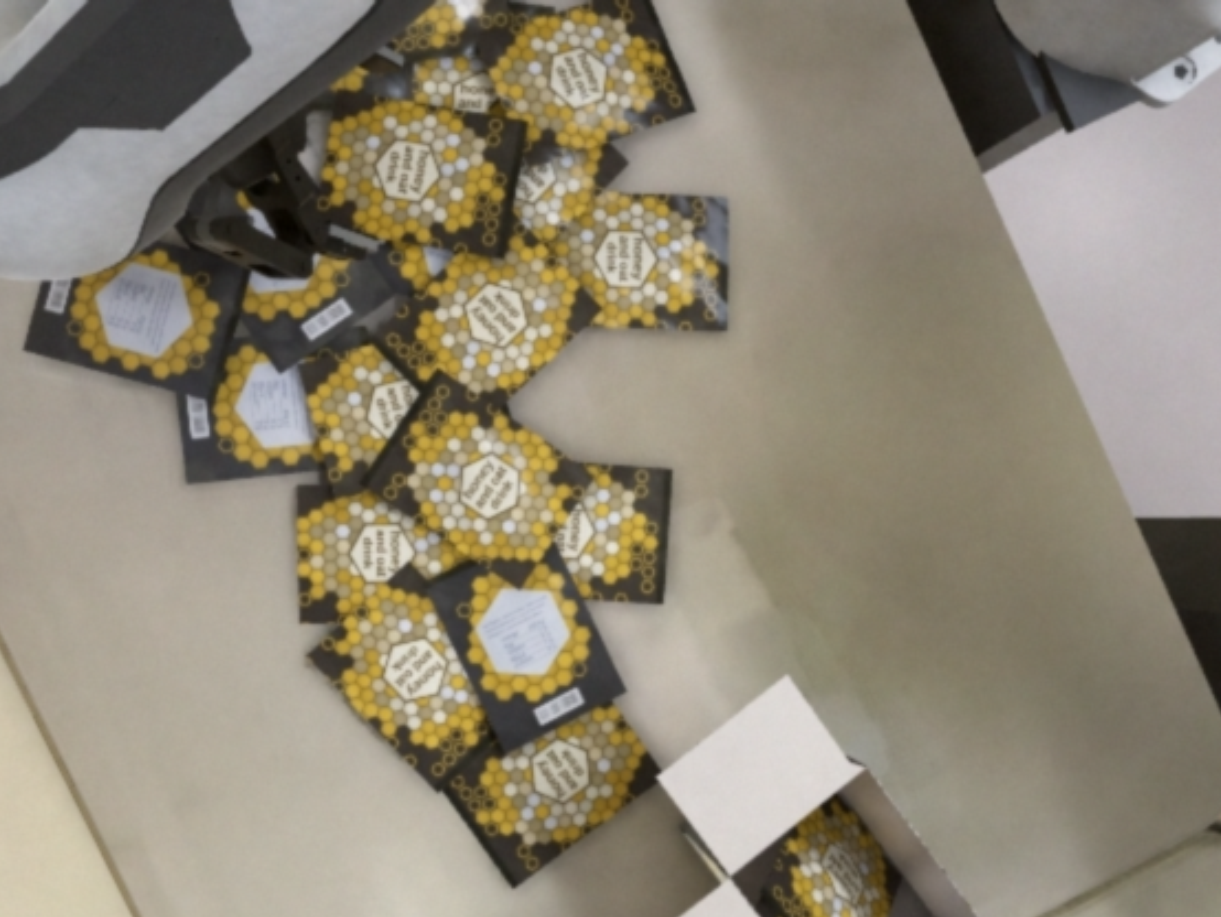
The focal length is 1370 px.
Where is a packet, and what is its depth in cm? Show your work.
Position in the image: (424, 197)
Edge pixels: (324, 157), (515, 190)
Size in pixels = √((515 - 324)² + (190 - 157)²) = 194 px
Actual size ≈ 10.4 cm
Depth = focal length × actual size / size in pixels = 1370 × 10.4 / 194 = 73.4 cm
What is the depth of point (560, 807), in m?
0.752
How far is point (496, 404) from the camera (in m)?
0.744
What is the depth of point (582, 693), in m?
0.752
